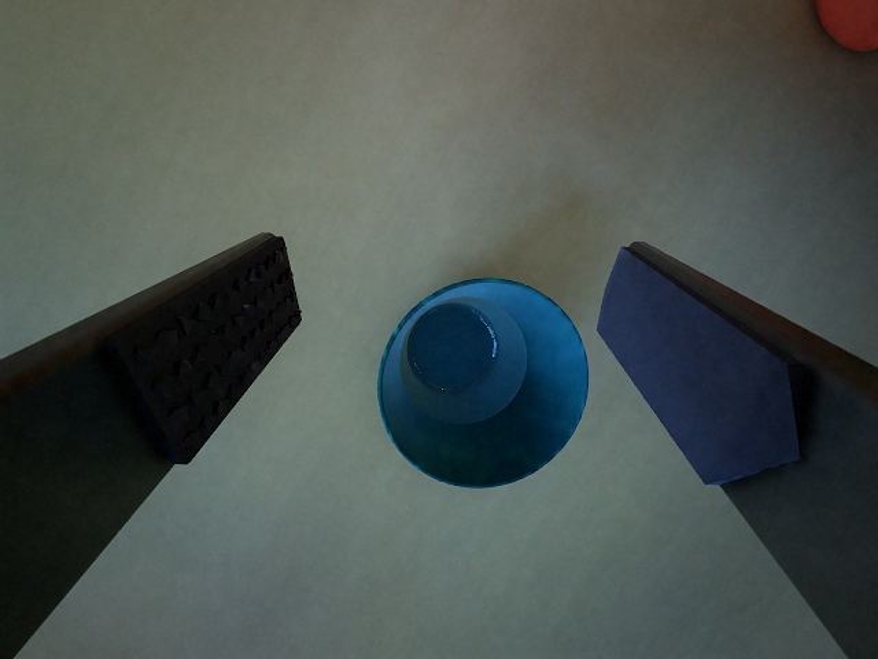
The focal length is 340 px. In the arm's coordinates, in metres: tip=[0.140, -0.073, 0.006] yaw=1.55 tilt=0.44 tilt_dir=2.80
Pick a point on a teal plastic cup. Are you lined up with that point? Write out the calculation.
Teal plastic cup: at (509, 348)
Going straight down, the gripper lands at: (422, 286)
Offset right in the picture ≈ 0.039 m
Offset up in the picture ≈ -0.028 m
Picture right, in the arm's axes = (cos(yaw), sin(yaw)) = (cos(1.55), sin(1.55)) = (0.021, 1.000)
Picture up, in the arm's axes = (-sin(yaw), cos(yaw)) = (-1.000, 0.021)
Move = offset right * picture right + offset up * picture up = 0.039 * (0.021, 1.000) + (-0.028) * (-1.000, 0.021) = (0.029, 0.038) m
New position = tip + move = (0.140, -0.073) + (0.029, 0.038) = (0.169, -0.035) m
Distance to move = sqrt(0.029^2 + 0.038^2) = 0.048 m
Lined up (within 0.02 m)? 0.048 >= 0.02, so no
